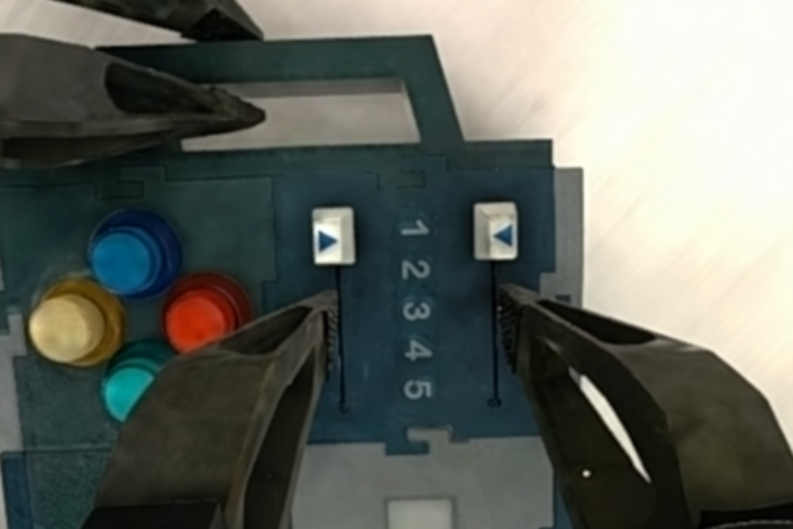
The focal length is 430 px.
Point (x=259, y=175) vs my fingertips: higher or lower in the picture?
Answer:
higher
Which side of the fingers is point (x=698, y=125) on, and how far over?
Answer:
right by 6.3 inches
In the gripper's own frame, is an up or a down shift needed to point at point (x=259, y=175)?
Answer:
up
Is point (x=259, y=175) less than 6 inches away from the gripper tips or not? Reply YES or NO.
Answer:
YES
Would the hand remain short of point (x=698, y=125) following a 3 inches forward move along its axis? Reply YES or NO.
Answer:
YES
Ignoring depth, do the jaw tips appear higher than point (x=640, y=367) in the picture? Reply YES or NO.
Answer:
YES
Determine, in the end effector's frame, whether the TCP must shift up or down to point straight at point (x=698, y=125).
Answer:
up
